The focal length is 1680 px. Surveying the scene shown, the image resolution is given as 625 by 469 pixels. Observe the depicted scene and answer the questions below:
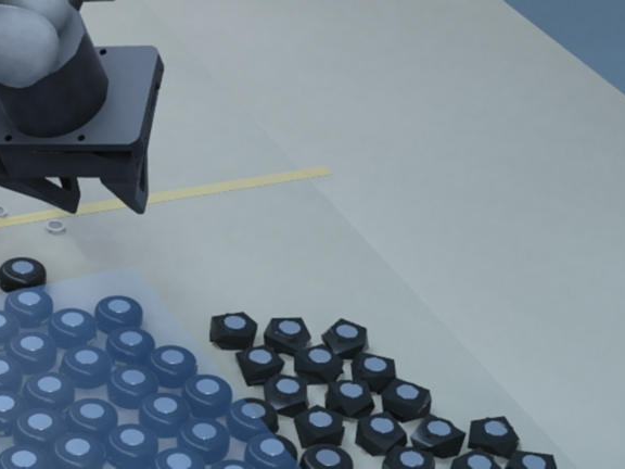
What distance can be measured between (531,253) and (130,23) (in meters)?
0.416

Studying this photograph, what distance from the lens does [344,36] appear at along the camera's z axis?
4.604 feet

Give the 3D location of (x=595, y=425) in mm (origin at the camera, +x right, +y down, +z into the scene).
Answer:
(168, 113, 999)

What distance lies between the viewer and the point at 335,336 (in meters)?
1.019

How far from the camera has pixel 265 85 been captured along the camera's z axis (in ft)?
4.304

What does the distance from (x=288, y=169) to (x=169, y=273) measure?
0.165 m

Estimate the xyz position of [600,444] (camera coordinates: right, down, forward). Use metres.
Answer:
(0.169, 0.123, 0.984)

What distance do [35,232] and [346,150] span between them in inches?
10.23

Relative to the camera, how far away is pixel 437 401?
998mm

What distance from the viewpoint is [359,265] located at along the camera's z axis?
3.646 ft

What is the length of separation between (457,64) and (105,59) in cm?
55.0

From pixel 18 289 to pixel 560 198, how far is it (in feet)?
1.365

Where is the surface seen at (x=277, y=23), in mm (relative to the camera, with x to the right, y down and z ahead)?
(-30, -177, 1408)

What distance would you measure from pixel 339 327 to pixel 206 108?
30.0 centimetres

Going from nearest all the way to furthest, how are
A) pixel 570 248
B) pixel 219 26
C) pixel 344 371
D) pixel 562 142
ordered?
pixel 344 371 → pixel 570 248 → pixel 562 142 → pixel 219 26

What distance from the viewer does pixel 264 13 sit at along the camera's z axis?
1.421 meters

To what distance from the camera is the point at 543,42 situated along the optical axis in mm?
1442

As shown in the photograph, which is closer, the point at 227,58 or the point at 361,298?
the point at 361,298

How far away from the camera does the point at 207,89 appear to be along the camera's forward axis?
4.240ft

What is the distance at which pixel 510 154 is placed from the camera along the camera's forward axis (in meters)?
1.267

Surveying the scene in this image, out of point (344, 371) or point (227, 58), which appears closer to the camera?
point (344, 371)

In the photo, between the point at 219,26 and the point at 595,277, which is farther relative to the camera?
the point at 219,26

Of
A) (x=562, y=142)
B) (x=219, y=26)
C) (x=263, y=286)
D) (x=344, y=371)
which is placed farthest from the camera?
(x=219, y=26)
